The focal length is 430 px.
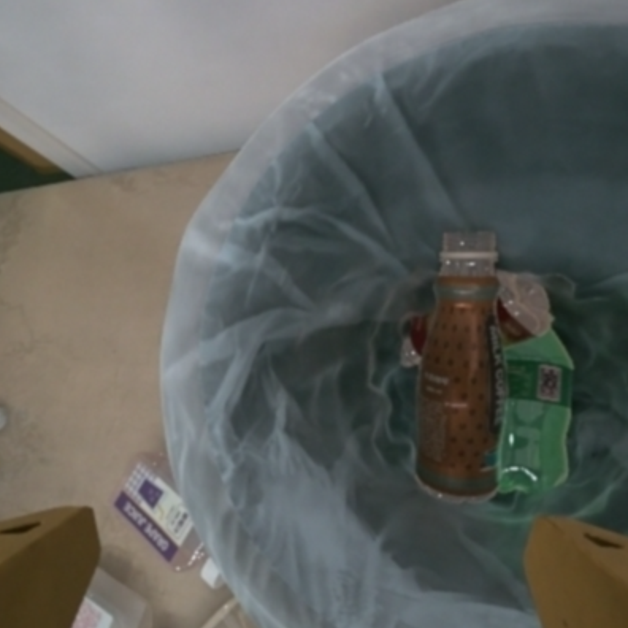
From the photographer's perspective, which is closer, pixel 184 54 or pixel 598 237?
pixel 598 237

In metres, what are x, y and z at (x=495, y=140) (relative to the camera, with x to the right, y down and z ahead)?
(0.088, -0.083, 0.206)

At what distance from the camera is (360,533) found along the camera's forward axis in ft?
0.592

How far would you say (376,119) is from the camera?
193 millimetres

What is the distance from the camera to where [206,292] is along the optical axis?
178 mm

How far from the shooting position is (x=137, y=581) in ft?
1.491

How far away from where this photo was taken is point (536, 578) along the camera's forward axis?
8.1 centimetres

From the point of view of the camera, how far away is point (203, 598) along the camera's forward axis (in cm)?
42.2

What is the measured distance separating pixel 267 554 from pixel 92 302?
543 millimetres

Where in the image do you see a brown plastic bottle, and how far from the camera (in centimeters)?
(460, 416), 25.8 centimeters

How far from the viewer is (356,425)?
294 millimetres

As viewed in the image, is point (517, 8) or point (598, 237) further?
point (598, 237)

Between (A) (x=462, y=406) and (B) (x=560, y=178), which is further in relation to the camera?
(A) (x=462, y=406)

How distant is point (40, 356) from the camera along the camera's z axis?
603 millimetres

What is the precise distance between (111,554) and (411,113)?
52.9 centimetres

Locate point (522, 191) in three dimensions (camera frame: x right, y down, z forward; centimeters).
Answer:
(11.4, -6.7, 23.2)

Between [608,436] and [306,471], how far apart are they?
0.768 ft

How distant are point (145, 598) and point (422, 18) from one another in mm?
545
